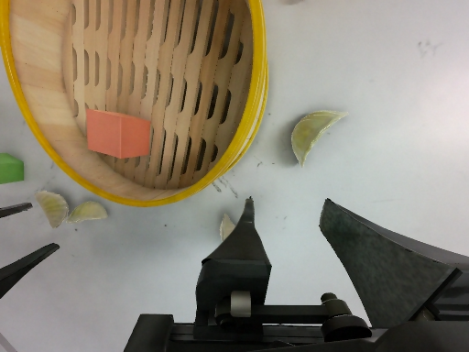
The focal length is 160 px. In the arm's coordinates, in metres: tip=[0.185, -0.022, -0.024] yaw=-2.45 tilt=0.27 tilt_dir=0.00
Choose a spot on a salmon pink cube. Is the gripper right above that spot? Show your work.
Salmon pink cube: at (115, 129)
Spot straight below the gripper: (281, 187)
Offset right in the picture: about -0.142 m
Offset up in the picture: about 0.054 m
Picture right, in the arm's axes = (cos(yaw), sin(yaw)) = (cos(-2.45), sin(-2.45)) = (-0.770, -0.638)
Picture up, in the arm's axes = (-sin(yaw), cos(yaw)) = (0.638, -0.770)
Move = offset right * picture right + offset up * picture up = -0.142 * (-0.770, -0.638) + 0.054 * (0.638, -0.770) = (0.144, 0.049) m
New position = tip + move = (0.185, -0.022) + (0.144, 0.049) = (0.329, 0.027) m
Length of the move = sqrt(0.144^2 + 0.049^2) = 0.152 m
Lined up (within 0.02 m)? 0.152 >= 0.02, so no
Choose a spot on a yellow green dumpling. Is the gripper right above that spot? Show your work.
Yellow green dumpling: at (314, 120)
Spot straight below the gripper: (281, 187)
Offset right in the picture: about 0.018 m
Offset up in the picture: about 0.069 m
Picture right, in the arm's axes = (cos(yaw), sin(yaw)) = (cos(-2.45), sin(-2.45)) = (-0.770, -0.638)
Picture up, in the arm's axes = (-sin(yaw), cos(yaw)) = (0.638, -0.770)
Move = offset right * picture right + offset up * picture up = 0.018 * (-0.770, -0.638) + 0.069 * (0.638, -0.770) = (0.030, -0.065) m
New position = tip + move = (0.185, -0.022) + (0.030, -0.065) = (0.215, -0.087) m
Length of the move = sqrt(0.030^2 + (-0.065)^2) = 0.072 m
Lined up (within 0.02 m)? 0.072 >= 0.02, so no
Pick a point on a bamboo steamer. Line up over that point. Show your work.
Bamboo steamer: at (106, 60)
Spot straight below the gripper: (281, 187)
Offset right in the picture: about -0.180 m
Offset up in the picture: about 0.119 m
Picture right, in the arm's axes = (cos(yaw), sin(yaw)) = (cos(-2.45), sin(-2.45)) = (-0.770, -0.638)
Picture up, in the arm's axes = (-sin(yaw), cos(yaw)) = (0.638, -0.770)
Move = offset right * picture right + offset up * picture up = -0.180 * (-0.770, -0.638) + 0.119 * (0.638, -0.770) = (0.215, 0.023) m
New position = tip + move = (0.185, -0.022) + (0.215, 0.023) = (0.400, 0.001) m
Length of the move = sqrt(0.215^2 + 0.023^2) = 0.216 m
Lined up before the move (within 0.02 m)? 0.216 >= 0.02, so no
